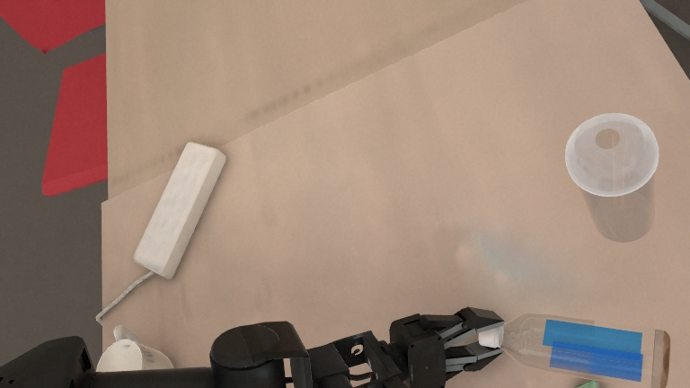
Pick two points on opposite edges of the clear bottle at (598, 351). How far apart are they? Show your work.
True size ≈ 18.7 cm
Endpoints: (496, 338), (669, 360)
Size in the image = √((669 - 496)² + (360 - 338)²) = 174 px
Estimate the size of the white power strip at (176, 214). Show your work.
True size ≈ 23.6 cm
Endpoints: (151, 270), (207, 146)
Size in the image = √((207 - 151)² + (270 - 146)²) = 136 px
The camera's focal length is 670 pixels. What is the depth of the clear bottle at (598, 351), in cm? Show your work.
Distance = focal length · true size / size in the image = 670 · 18.7 / 174 = 72.0 cm
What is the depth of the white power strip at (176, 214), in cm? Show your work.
Distance = focal length · true size / size in the image = 670 · 23.6 / 136 = 116.3 cm
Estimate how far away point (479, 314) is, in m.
0.806
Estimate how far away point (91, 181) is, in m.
1.810
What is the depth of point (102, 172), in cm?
179.0
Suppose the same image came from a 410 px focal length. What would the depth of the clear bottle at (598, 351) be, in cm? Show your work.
Distance = focal length · true size / size in the image = 410 · 18.7 / 174 = 44.1 cm
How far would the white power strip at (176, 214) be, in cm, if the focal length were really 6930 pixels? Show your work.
Distance = focal length · true size / size in the image = 6930 · 23.6 / 136 = 1202.6 cm
